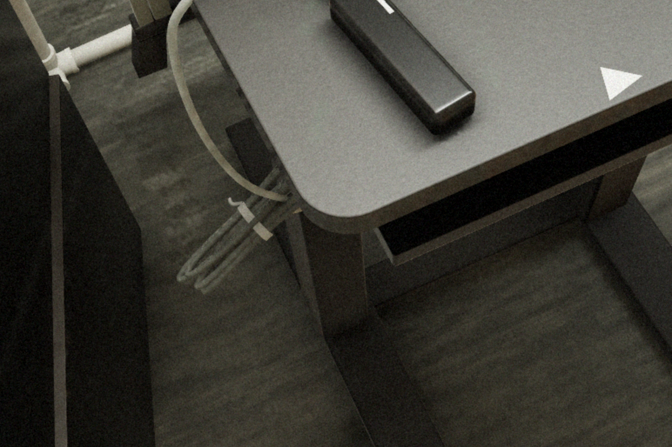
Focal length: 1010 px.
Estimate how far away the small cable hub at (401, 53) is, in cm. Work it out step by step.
Real span: about 3.2 cm
Endpoints: (379, 73), (423, 35)
Span in the image = sqrt((423 - 379)^2 + (73 - 35)^2) = 58 px
Distance from the camera = focal length * real span / span in the image = 1010 * 3.2 / 58 = 55.7 cm
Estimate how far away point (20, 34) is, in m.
1.120
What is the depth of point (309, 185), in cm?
53.7
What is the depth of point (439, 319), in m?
1.464
